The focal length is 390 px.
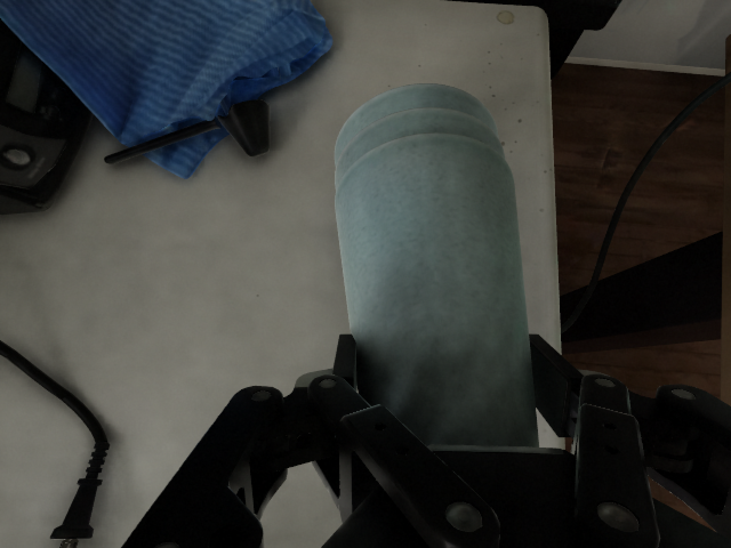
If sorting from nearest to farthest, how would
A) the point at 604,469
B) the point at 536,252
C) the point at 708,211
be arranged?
the point at 604,469 < the point at 536,252 < the point at 708,211

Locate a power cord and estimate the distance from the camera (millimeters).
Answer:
(70, 531), 187 millimeters

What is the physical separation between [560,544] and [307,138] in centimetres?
25.3

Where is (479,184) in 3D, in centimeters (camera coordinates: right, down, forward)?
(4.5, -3.5, 15.4)

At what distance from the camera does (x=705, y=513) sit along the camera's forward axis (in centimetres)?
10.0

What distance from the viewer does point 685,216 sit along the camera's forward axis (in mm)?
1274

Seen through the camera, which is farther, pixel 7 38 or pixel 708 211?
pixel 708 211

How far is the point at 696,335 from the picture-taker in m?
0.502

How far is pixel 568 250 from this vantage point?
48.66 inches

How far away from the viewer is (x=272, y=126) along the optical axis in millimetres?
269

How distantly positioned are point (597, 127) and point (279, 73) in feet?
4.699

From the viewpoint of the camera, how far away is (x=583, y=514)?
0.067m

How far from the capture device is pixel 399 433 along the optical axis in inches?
3.40

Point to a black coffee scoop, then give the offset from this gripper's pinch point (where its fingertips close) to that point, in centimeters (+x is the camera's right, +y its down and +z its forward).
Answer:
(242, 118), offset (-10.4, -12.7, 7.0)

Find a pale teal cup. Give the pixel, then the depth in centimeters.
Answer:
(371, 113), 18.1 centimeters

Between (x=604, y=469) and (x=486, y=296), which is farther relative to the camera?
(x=486, y=296)

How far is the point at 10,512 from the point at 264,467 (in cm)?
20.6

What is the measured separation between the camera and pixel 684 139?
1.343 meters

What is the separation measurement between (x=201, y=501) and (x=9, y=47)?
0.288 m

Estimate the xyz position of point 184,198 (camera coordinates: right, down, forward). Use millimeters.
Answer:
(-118, -49, 255)
